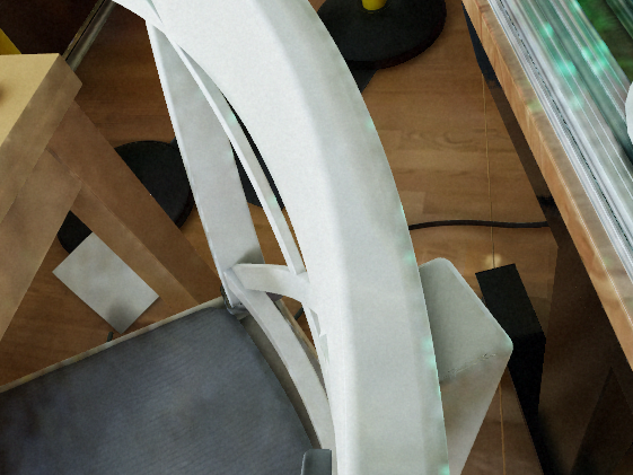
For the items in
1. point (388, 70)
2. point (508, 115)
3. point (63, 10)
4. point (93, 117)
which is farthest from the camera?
point (63, 10)

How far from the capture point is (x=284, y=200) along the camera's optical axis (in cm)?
26.6

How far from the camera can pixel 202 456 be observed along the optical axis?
1.899 ft

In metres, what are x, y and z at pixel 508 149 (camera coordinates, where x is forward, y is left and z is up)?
(1.262, -0.409, 0.188)

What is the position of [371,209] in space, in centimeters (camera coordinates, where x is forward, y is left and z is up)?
(15.3, -1.4, 0.7)

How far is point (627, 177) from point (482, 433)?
770 mm

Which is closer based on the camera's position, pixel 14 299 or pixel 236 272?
pixel 14 299

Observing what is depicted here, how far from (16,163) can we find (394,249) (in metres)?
0.435

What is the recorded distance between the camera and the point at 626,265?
30.5 centimetres

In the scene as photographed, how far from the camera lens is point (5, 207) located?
18.91 inches

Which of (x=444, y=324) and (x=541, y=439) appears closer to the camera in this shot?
(x=444, y=324)

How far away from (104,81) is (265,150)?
1.634 metres

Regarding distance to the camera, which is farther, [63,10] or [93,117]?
[63,10]

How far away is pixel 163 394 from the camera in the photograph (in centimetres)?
62.9

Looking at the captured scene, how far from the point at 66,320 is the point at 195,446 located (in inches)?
33.13

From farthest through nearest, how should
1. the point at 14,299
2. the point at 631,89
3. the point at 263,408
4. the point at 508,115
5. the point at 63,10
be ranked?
the point at 63,10 → the point at 263,408 → the point at 14,299 → the point at 508,115 → the point at 631,89

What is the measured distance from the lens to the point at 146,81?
1.699 meters

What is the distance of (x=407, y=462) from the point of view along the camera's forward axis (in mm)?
112

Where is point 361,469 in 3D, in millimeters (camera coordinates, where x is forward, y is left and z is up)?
(113, -9, -44)

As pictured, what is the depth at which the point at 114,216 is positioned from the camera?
622 mm

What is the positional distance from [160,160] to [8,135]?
975 mm

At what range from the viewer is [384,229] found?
0.148 m

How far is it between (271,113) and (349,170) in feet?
0.298
